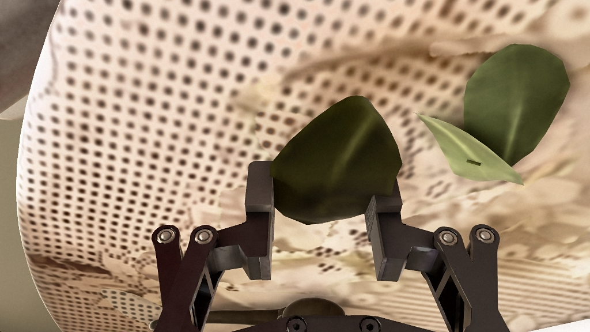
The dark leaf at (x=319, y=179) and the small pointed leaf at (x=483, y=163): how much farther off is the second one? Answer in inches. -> 2.6
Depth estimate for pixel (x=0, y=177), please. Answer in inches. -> 59.4
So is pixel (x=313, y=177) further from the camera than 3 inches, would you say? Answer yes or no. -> yes
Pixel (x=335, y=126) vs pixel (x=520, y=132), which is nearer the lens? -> pixel (x=335, y=126)
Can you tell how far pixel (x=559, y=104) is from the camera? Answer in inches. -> 7.0
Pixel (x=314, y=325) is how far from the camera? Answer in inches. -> 3.8
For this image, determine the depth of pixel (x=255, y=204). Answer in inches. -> 4.9
